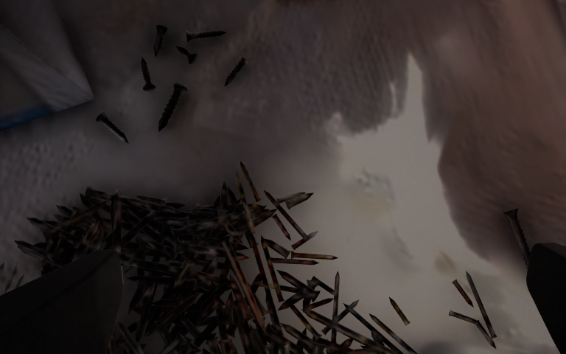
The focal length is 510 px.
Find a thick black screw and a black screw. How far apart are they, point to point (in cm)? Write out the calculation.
Thick black screw: at (182, 90), depth ~ 21.0 cm
Black screw: at (107, 123), depth ~ 20.6 cm
Difference in the image plane ~ 3.3 cm
Depth difference = 21.0 - 20.6 = 0.4 cm
Straight-line distance = sqrt(difference in the image plane**2 + depth difference**2) = sqrt(3.3**2 + 0.4**2) = 3.3 cm
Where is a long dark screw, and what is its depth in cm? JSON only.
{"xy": [518, 233], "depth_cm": 20.0}
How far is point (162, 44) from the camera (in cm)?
22.2
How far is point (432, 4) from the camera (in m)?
0.232
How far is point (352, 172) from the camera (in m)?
0.209
